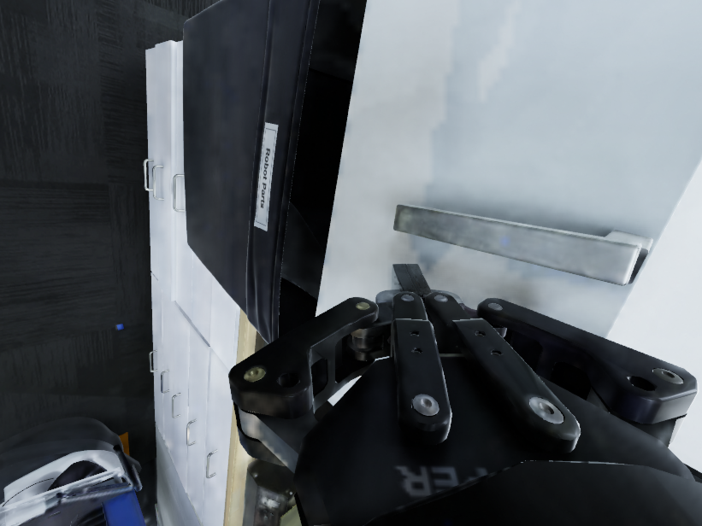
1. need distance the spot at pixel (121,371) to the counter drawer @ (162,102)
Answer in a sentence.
The distance of the spot at pixel (121,371) from the counter drawer @ (162,102) is about 1186 millimeters.
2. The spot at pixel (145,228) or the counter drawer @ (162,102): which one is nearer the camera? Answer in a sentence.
Between the spot at pixel (145,228) and the counter drawer @ (162,102), the one closer to the camera is the counter drawer @ (162,102).
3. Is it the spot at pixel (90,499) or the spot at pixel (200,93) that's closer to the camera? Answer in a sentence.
Looking at the spot at pixel (90,499) and the spot at pixel (200,93), the camera sits closer to the spot at pixel (200,93).
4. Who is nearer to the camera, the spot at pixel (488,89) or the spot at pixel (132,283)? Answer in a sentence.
Between the spot at pixel (488,89) and the spot at pixel (132,283), the one that comes first in depth is the spot at pixel (488,89).
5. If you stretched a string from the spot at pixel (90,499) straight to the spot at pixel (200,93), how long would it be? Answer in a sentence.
The 3D distance between the spot at pixel (90,499) and the spot at pixel (200,93) comes to 1446 millimeters.
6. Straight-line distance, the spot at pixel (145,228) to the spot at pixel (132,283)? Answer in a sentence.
The vector from the spot at pixel (145,228) to the spot at pixel (132,283) has a length of 243 millimeters.
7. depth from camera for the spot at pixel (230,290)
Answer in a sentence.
The scene depth at the spot at pixel (230,290) is 384 millimeters.
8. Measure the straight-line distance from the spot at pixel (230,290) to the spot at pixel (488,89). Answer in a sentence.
From the spot at pixel (230,290) to the spot at pixel (488,89) it is 338 millimeters.
